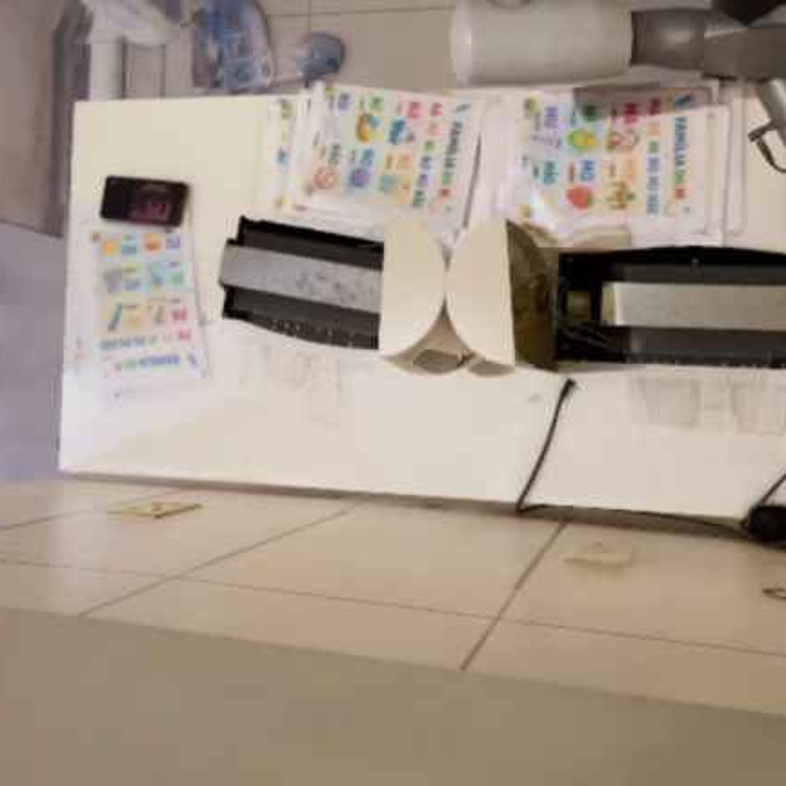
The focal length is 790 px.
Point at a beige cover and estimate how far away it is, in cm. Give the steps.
Location: (503, 335)
Opposite edges: (493, 218), (503, 363)
Size in pixels = √((503 − 493)² + (363 − 218)²) = 145 px
True size ≈ 16.0 cm
Distance = focal length × true size ÷ size in pixels = 790 × 16.0 ÷ 145 = 87.2 cm
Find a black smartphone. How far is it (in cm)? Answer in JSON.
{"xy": [120, 197], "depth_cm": 136.1}
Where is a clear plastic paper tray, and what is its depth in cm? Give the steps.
Location: (697, 392)
Opposite edges: (628, 387), (764, 392)
Size in pixels = √((764 − 628)² + (392 − 387)²) = 136 px
True size ≈ 18.9 cm
Distance = focal length × true size ÷ size in pixels = 790 × 18.9 ÷ 136 = 109.8 cm
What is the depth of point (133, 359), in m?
1.369
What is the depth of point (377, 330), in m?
1.231
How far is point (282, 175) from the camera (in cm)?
131.7
